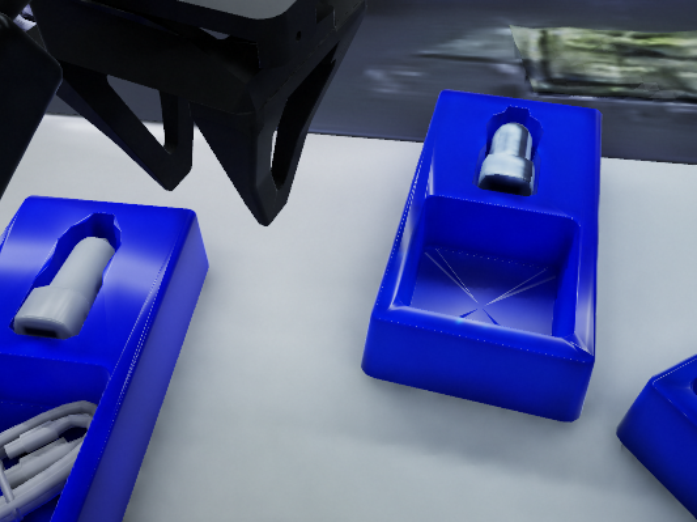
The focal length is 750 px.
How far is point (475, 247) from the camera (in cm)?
32.8
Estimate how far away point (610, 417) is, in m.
0.272
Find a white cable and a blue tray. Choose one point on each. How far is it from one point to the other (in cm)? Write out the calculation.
White cable: at (18, 483), depth ≈ 25.0 cm
Blue tray: at (471, 278), depth ≈ 31.9 cm
Gap across the image ≈ 18.2 cm
Depth gap = 31.9 - 25.0 = 6.9 cm
Total distance = √(gap across the image² + depth gap²) = √(18.2² + 6.9²) = 19.5 cm
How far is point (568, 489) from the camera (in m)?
0.252
